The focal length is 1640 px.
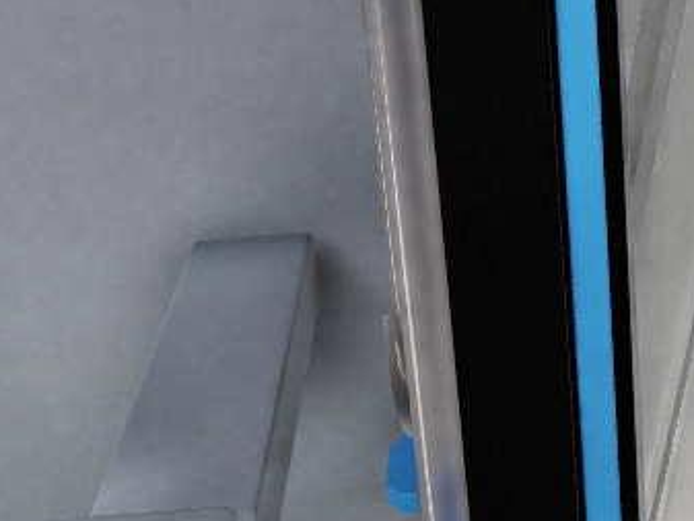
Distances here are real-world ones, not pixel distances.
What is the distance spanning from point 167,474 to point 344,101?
0.101 meters

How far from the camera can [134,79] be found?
0.314 metres

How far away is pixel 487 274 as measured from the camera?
161 millimetres

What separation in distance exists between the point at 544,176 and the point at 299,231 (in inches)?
6.65

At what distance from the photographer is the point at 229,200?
32.2cm

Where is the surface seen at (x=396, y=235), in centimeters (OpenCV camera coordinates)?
(0.5, -0.2, 16.1)

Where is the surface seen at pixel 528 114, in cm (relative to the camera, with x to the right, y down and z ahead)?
(1.7, -1.4, 15.5)

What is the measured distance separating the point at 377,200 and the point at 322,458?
59mm

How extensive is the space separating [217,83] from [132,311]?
0.051 metres

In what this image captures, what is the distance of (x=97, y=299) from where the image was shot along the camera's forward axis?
33.2 centimetres

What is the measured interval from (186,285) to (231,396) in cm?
5.0

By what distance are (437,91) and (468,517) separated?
0.154 feet

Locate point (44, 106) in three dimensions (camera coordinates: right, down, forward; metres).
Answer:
(-0.057, -0.029, 0.317)

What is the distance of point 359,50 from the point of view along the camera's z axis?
0.309 meters

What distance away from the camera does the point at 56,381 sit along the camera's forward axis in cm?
33.9

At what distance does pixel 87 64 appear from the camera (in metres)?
0.313

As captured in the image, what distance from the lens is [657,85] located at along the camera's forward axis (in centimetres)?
32.5

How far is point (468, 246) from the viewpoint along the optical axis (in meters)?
0.160
